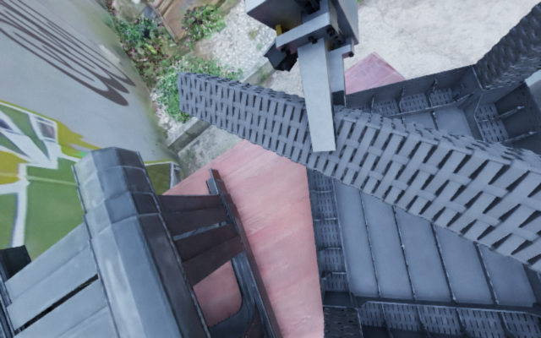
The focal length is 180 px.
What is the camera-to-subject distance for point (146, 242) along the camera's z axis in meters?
0.25

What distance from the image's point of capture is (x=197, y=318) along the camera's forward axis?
10.34 inches

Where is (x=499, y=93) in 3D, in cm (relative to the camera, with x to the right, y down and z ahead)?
(49.6, -16.4, 38.3)

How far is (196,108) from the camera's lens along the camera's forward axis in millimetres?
231

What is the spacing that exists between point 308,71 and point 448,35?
5.743ft

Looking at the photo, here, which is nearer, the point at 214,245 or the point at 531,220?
the point at 531,220

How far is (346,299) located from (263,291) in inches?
7.72

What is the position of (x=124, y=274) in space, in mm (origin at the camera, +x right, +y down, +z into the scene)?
(-191, 138, 231)

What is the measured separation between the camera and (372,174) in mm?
147

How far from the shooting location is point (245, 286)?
496 mm

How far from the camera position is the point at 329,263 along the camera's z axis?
44.9 cm

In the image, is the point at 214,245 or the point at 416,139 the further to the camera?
the point at 214,245

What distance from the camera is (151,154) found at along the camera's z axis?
1.36m

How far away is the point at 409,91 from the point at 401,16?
1.40m

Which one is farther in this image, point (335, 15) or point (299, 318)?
point (299, 318)

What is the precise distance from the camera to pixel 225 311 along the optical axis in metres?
0.51

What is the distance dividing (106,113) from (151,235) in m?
1.41
